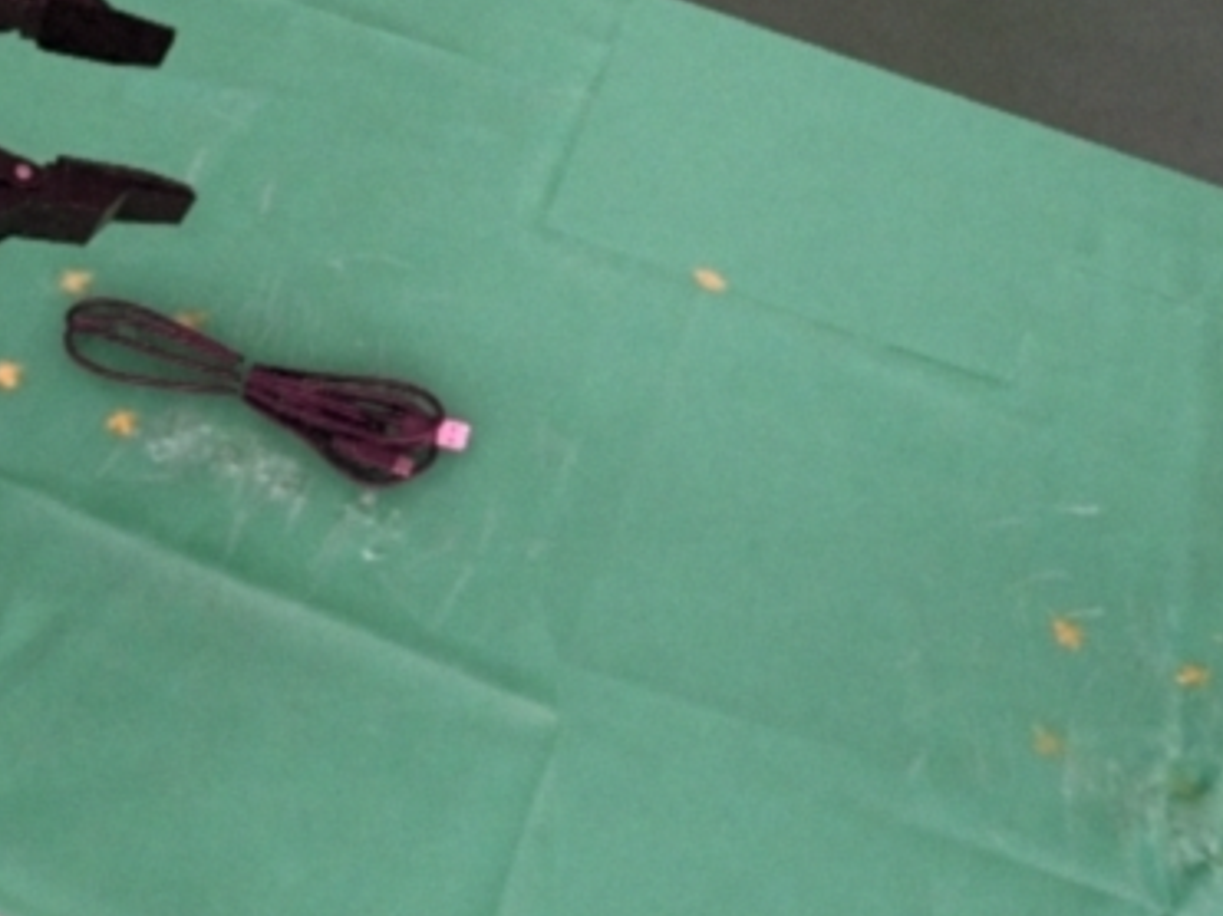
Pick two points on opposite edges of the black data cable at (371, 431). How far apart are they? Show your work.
True span ~ 9.0 cm
Edges: (264, 416), (464, 445)
Span in pixels = sqrt((464 - 264)**2 + (445 - 416)**2) = 202 px
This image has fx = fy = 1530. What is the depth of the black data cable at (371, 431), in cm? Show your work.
Distance = focal length * true span / span in pixels = 1530 * 9.0 / 202 = 68.2 cm
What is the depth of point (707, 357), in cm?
74.7
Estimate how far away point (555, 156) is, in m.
0.815
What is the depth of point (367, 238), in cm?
76.2
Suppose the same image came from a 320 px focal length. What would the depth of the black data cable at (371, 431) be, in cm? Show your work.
Distance = focal length * true span / span in pixels = 320 * 9.0 / 202 = 14.3 cm
